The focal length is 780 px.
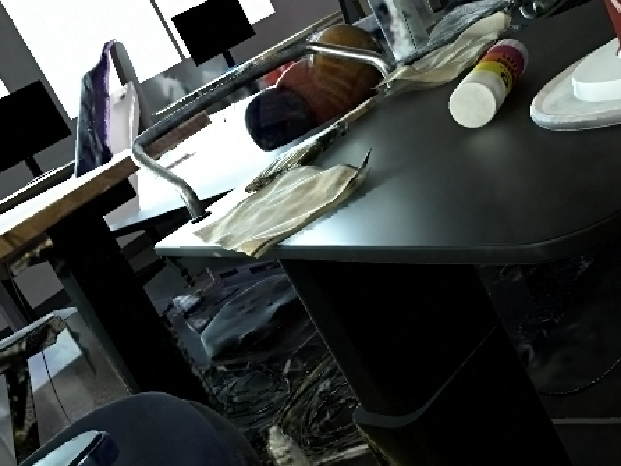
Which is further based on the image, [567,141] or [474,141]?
[474,141]

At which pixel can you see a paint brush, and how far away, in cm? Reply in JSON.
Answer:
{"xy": [315, 146], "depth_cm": 68.6}

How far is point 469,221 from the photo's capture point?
360mm

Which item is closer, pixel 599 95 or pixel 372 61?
pixel 599 95

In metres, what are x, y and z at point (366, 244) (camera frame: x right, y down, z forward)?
(0.029, 0.006, 0.403)

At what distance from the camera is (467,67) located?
2.434ft

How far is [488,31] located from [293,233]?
43.8 cm

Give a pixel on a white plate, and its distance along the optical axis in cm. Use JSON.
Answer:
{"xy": [585, 103], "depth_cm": 42.8}

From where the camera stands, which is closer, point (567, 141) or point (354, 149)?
point (567, 141)

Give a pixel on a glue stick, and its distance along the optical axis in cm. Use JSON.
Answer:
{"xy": [510, 59], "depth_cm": 55.9}

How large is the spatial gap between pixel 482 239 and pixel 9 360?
2.788ft

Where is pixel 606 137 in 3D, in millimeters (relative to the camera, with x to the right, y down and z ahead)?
(138, -45, 377)

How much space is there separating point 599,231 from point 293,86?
5.458ft

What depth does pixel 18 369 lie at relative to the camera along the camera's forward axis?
106.1cm

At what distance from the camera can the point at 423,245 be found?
36.0 centimetres

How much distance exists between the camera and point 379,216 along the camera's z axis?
439 mm

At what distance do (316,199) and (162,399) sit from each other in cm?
47.3

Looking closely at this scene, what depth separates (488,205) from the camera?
369 millimetres

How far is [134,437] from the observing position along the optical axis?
0.852 metres

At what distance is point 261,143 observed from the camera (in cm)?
195.8
